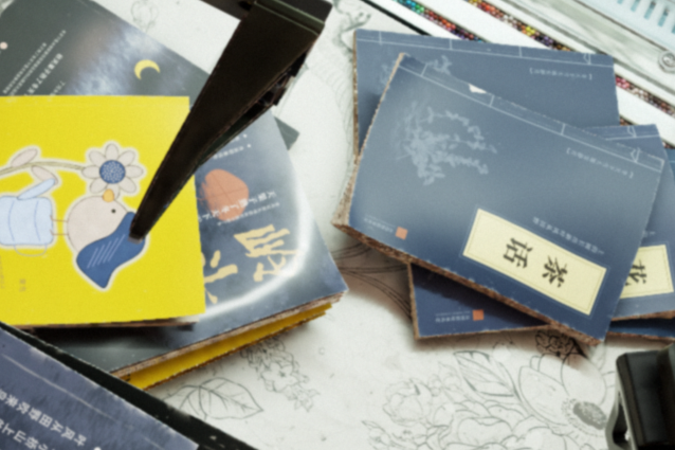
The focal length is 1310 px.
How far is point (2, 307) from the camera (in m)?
0.74
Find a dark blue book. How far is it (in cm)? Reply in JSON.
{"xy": [438, 192], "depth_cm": 81.4}
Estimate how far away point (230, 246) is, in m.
0.79
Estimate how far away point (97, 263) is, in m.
0.76
